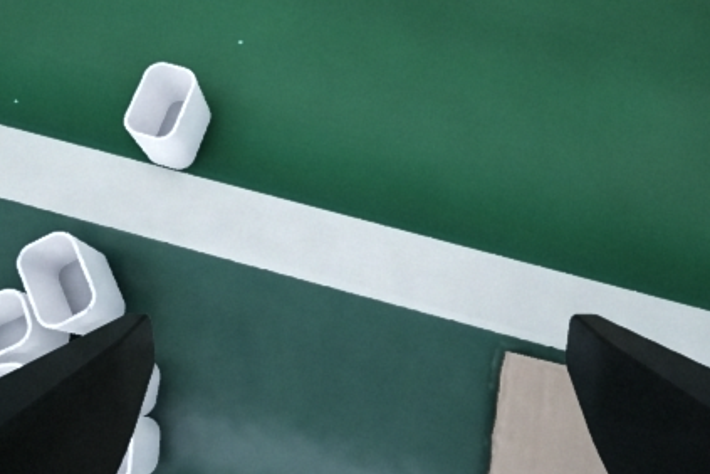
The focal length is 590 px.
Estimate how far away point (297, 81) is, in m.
0.356
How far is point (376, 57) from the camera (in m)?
0.363
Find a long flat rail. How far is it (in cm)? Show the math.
Pixel: (175, 197)
Opposite edges: (337, 289), (356, 218)
Size in the image = √((356 - 337)² + (289 - 218)²) = 73 px
Physical size ≈ 4.0 cm
Depth = focal length × physical size / size in the image = 590 × 4.0 / 73 = 32.3 cm
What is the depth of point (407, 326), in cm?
30.8
